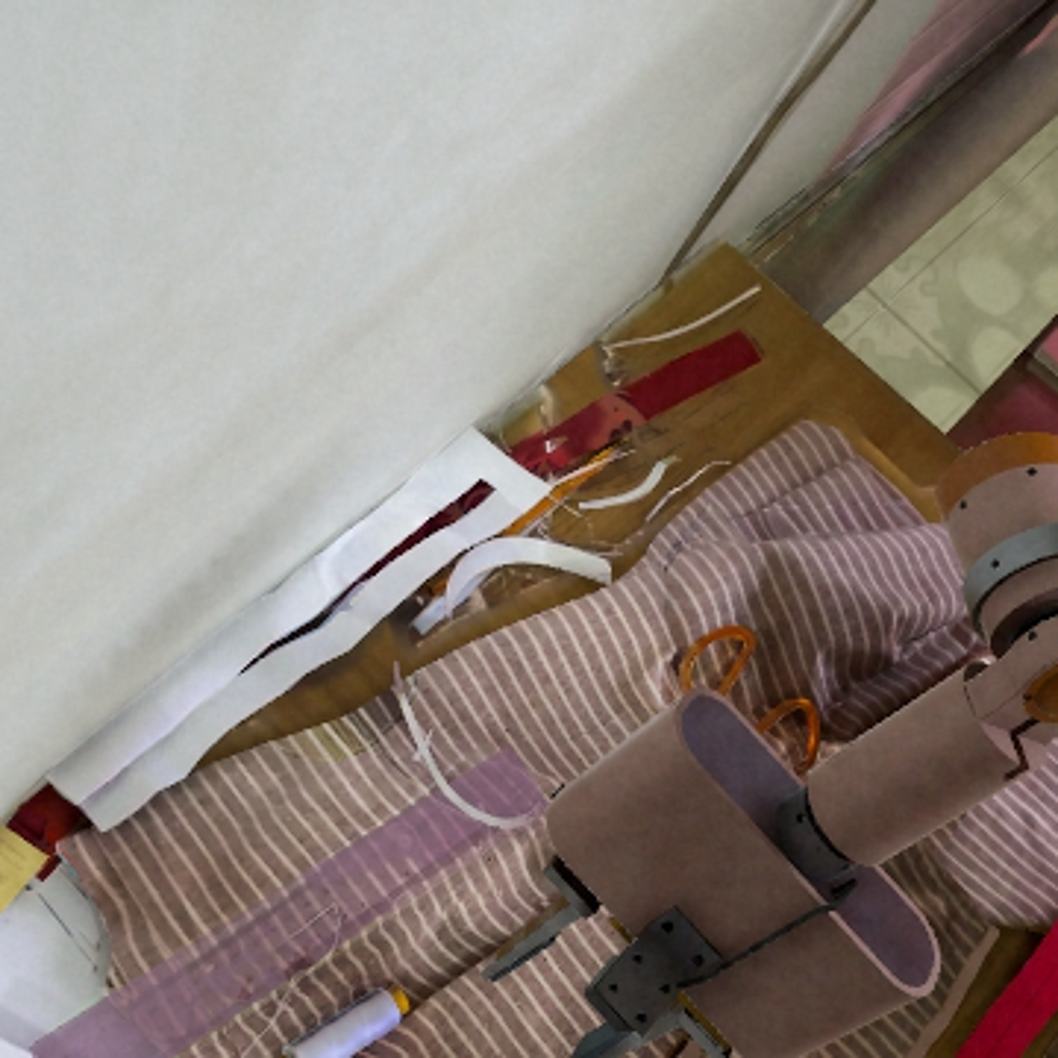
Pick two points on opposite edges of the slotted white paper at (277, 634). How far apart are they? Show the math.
Real size ≈ 29.9 cm
Edges: (46, 778), (534, 476)
Size in the image = √((534 - 46)² + (778 - 476)²) = 574 px
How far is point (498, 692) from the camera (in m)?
0.899
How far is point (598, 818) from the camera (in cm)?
70.1
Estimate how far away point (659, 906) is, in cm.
70.4
